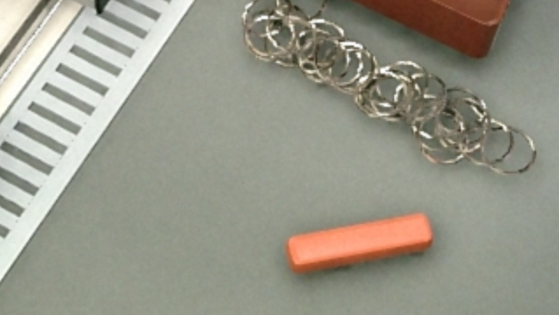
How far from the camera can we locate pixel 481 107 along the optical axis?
62.5 centimetres

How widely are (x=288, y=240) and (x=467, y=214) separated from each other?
77mm

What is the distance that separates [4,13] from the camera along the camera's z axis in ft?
2.094

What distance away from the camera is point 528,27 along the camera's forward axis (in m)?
0.652

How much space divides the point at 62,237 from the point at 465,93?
0.184 m

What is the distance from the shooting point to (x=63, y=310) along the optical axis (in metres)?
0.579

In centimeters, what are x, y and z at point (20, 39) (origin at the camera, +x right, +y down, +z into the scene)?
(-11.6, -5.3, 64.3)

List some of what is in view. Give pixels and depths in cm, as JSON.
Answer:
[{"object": "small red bar", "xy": [333, 254], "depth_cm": 58.5}]

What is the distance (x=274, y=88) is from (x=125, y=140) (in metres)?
0.069

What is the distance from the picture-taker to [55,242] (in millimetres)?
592

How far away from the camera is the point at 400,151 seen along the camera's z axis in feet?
2.035

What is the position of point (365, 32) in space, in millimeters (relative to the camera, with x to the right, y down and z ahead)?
(38, -55, 646)

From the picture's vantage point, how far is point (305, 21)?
2.080 feet

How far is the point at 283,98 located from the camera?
0.628m
